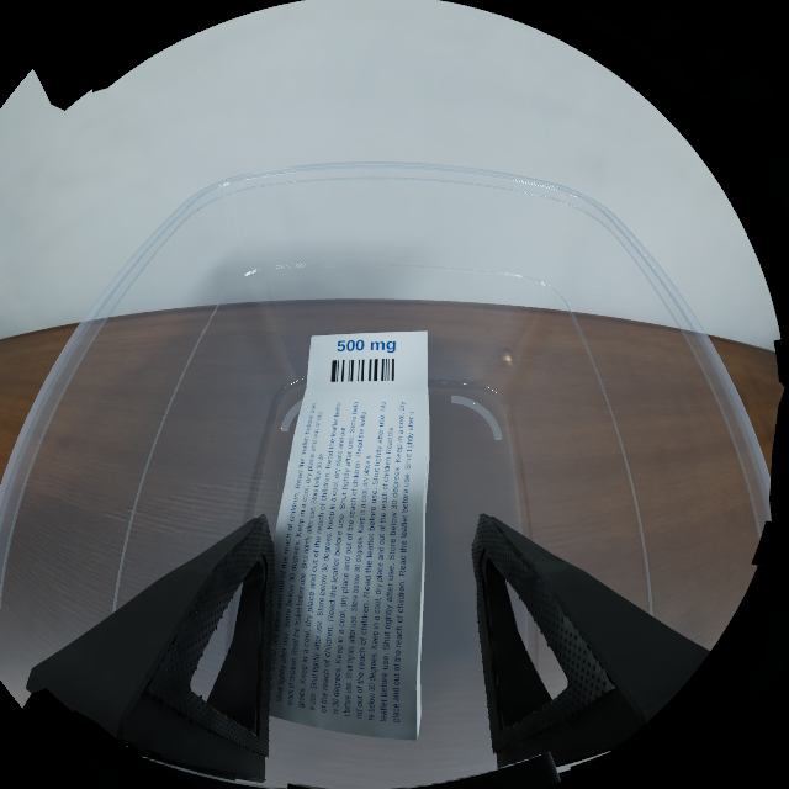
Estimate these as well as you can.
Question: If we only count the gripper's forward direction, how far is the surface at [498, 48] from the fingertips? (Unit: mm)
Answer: 47 millimeters.

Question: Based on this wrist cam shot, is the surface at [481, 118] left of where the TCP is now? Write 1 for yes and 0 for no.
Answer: 0

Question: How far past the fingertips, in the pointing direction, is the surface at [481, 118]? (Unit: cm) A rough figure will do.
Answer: 7 centimeters.

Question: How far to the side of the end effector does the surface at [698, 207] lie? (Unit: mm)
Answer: Right 190 millimeters.

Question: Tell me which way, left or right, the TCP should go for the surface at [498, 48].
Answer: Right.

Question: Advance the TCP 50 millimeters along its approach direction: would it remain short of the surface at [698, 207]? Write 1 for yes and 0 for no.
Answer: 1

